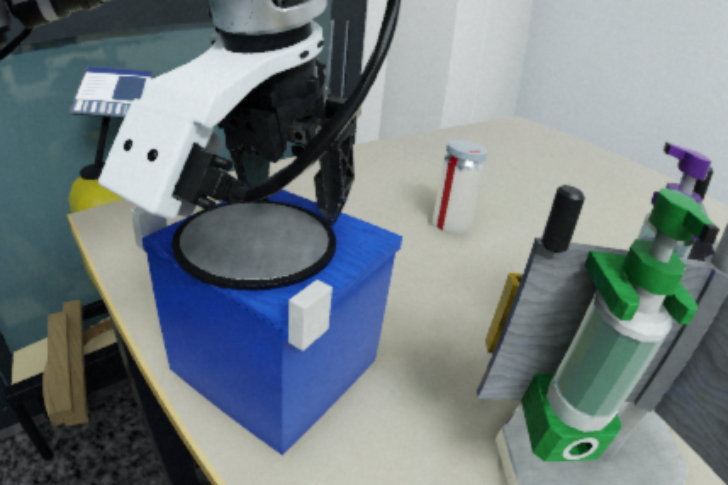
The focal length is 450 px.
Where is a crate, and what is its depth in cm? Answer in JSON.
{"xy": [235, 345], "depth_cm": 25.5}
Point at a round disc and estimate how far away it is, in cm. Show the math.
Location: (301, 236)
Opposite edges: (171, 245), (335, 245)
Apparent size = 335 − 171 = 164 px
True size ≈ 10.1 cm
Distance from the camera = focal length × true size ÷ apparent size = 450 × 10.1 ÷ 164 = 27.7 cm
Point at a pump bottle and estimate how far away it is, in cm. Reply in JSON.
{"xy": [627, 350], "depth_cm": 15.8}
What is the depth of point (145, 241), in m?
0.277
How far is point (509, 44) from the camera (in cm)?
138.4
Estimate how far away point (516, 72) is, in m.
1.490
